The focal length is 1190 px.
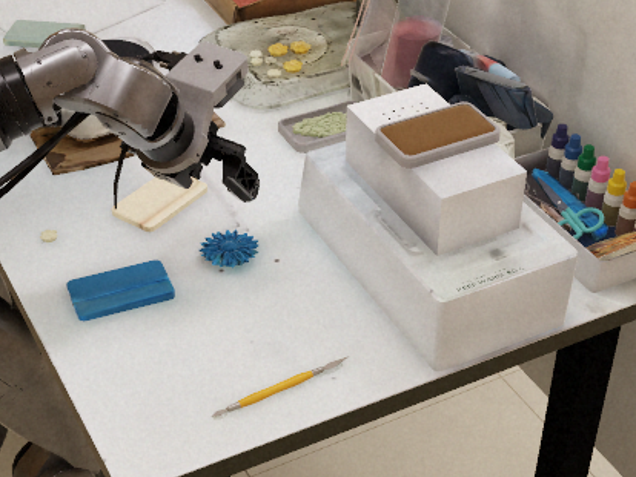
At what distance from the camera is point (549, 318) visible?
1.043 m

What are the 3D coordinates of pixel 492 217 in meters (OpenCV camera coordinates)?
(0.148, -0.018, 1.012)

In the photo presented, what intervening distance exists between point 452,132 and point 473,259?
11.3 cm

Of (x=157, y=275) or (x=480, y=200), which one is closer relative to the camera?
(x=480, y=200)

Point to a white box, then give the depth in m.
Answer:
(450, 189), 0.980 m

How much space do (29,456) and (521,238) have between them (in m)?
0.675

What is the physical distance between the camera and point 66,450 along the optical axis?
4.433ft

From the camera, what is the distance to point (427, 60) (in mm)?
1245

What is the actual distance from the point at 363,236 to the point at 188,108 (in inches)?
7.74

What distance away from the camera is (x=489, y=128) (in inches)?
40.70

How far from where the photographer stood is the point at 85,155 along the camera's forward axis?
1.267 meters

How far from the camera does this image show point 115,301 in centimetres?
107.4

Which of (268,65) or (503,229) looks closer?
(503,229)

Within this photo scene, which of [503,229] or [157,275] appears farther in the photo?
[157,275]

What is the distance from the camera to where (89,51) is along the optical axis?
0.904 metres

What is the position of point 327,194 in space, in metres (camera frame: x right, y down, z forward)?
(0.009, -0.041, 1.109)

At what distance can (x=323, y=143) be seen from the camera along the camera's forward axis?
4.210 feet

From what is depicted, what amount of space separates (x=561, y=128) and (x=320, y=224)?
10.26 inches

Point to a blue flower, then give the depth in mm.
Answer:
(231, 252), 1126 mm
